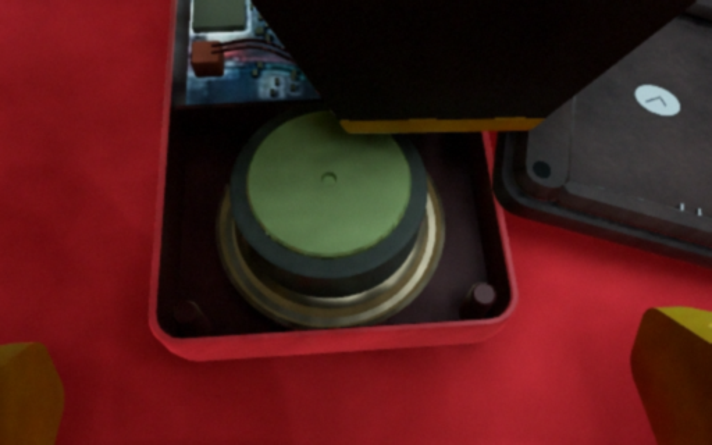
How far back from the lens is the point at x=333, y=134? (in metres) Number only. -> 0.116
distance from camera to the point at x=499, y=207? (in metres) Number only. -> 0.119
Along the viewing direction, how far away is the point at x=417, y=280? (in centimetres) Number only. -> 12.5
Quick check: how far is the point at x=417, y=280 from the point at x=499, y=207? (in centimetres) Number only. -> 2.2
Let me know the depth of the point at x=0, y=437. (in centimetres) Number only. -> 8.2
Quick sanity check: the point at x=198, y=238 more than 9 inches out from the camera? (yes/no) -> No.
